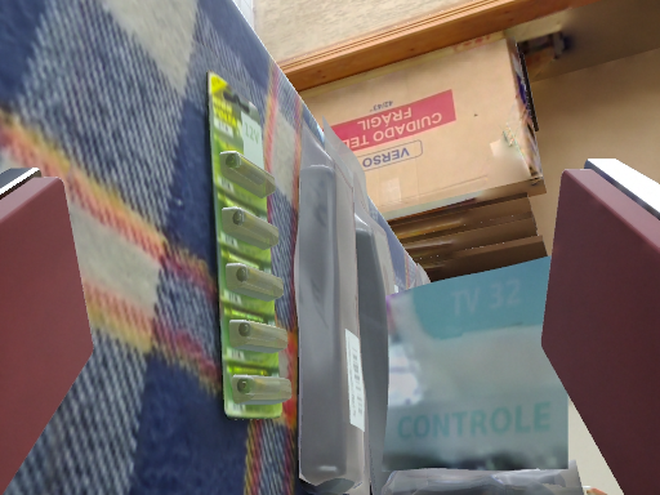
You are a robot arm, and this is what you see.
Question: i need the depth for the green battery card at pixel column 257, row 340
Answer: 26.5 cm

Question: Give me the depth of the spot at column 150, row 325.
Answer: 22.0 cm

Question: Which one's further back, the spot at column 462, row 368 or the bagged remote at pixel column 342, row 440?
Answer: the bagged remote at pixel column 342, row 440

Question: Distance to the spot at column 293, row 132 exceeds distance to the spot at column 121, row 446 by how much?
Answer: 18.0 cm

